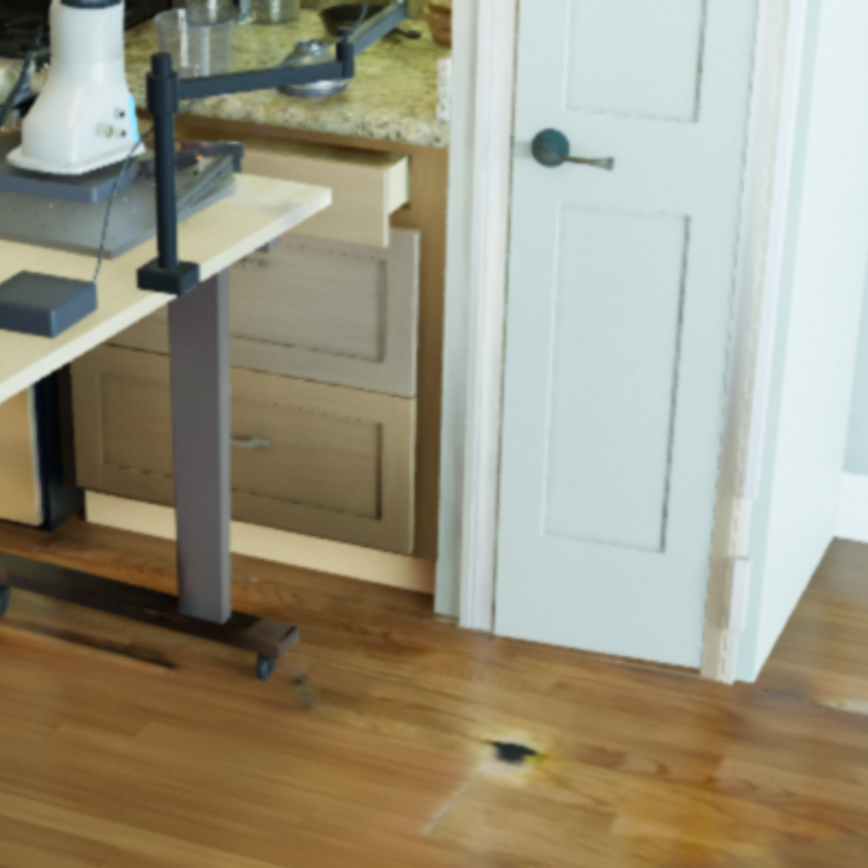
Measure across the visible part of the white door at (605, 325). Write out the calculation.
True size ≈ 36.4 cm
Edges: (505, 319), (730, 334)
Size in pixels = √((730 - 505)² + (334 - 319)²) = 225 px
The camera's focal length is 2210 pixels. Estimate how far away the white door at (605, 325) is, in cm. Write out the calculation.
Distance from the camera = focal length × true size / size in pixels = 2210 × 36.4 / 225 = 357.5 cm
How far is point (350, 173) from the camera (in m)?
3.508
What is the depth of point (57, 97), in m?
3.344
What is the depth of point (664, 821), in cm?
338.9
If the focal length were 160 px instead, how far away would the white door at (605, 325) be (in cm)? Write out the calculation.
Distance from the camera = focal length × true size / size in pixels = 160 × 36.4 / 225 = 25.9 cm
